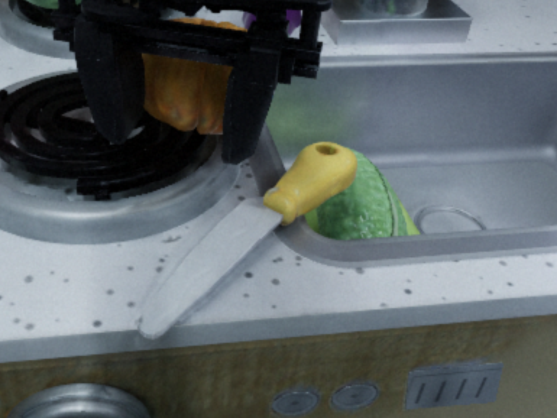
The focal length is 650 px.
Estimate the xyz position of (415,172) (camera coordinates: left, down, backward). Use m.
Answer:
(-0.088, -0.024, -0.432)

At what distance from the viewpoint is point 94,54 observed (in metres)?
0.228

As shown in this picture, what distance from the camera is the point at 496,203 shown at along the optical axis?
0.414m

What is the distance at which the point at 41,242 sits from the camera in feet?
0.815

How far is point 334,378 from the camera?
0.887ft

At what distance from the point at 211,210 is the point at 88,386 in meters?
0.087

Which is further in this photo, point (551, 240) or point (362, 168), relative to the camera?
point (362, 168)

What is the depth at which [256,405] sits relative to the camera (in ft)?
0.890

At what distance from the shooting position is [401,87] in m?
0.416

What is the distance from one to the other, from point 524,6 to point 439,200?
0.202m

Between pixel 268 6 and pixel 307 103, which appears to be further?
pixel 307 103

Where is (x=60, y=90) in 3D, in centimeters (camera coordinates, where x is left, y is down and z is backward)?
(10.9, -5.9, -31.3)

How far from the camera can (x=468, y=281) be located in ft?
0.846

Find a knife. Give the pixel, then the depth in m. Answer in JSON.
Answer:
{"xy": [298, 187], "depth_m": 0.267}

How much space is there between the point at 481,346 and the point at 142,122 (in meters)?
0.183

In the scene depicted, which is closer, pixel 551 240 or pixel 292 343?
pixel 292 343

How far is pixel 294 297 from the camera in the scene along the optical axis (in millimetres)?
241

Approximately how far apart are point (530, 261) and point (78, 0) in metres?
0.290
